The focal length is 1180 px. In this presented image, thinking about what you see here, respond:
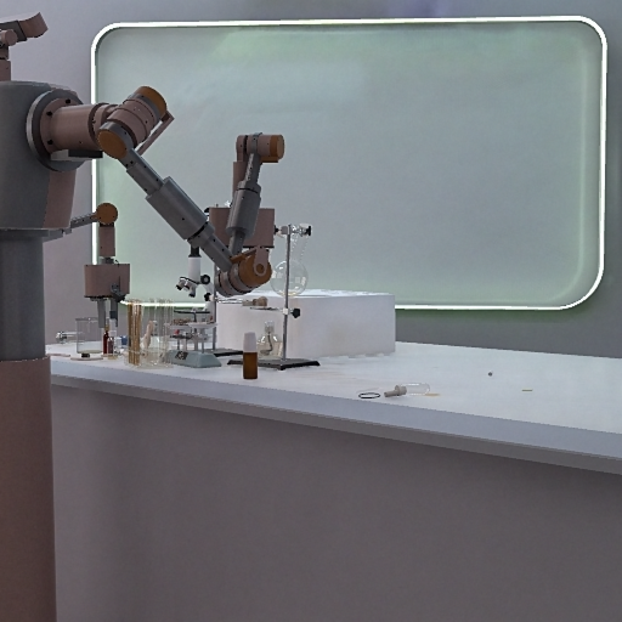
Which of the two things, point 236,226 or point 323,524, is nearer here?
point 323,524

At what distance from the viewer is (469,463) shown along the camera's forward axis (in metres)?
2.004

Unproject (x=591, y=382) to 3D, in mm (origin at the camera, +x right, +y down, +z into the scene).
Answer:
(586, 149, 2475)

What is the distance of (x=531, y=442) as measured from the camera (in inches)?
71.20

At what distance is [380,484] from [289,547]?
30.1cm

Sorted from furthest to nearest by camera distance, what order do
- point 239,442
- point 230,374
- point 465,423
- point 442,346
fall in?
point 442,346, point 230,374, point 239,442, point 465,423

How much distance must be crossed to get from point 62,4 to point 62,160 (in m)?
2.054

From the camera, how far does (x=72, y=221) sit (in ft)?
10.149

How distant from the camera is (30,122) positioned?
7.790 ft

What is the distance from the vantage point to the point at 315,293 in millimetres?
3287

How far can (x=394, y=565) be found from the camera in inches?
84.46

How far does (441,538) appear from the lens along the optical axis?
2058mm

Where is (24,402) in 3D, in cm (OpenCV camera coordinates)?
(-60.8, 19.5, 251.6)

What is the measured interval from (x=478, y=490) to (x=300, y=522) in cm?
46.5

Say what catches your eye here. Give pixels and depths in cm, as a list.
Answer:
- brown bottle [248,363]: 256.1 cm
- clear test tube rack [156,362]: 278.9 cm

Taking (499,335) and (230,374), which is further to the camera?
(499,335)

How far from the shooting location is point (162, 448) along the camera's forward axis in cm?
266.0

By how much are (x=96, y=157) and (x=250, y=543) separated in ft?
2.784
